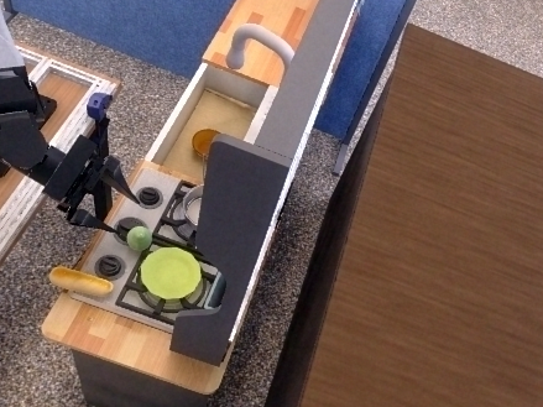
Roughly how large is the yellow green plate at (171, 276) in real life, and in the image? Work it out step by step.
True size ≈ 9.5 cm
Edges: (141, 273), (200, 273)
Size in pixels = 200 − 141 = 59 px
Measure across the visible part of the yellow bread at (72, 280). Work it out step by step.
True size ≈ 9.9 cm
Edges: (50, 273), (111, 292)
Size in pixels = √((111 − 50)² + (292 − 273)²) = 64 px
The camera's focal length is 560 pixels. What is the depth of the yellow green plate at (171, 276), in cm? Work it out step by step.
Distance = focal length × true size / size in pixels = 560 × 9.5 / 59 = 90.2 cm
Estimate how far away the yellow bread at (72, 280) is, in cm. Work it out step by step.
Distance = focal length × true size / size in pixels = 560 × 9.9 / 64 = 86.6 cm
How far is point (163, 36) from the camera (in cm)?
178.4
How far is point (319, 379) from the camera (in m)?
0.797
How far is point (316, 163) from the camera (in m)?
1.901
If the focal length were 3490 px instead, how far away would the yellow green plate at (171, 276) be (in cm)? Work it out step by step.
Distance = focal length × true size / size in pixels = 3490 × 9.5 / 59 = 561.9 cm
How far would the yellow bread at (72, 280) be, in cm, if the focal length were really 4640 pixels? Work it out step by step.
Distance = focal length × true size / size in pixels = 4640 × 9.9 / 64 = 717.8 cm
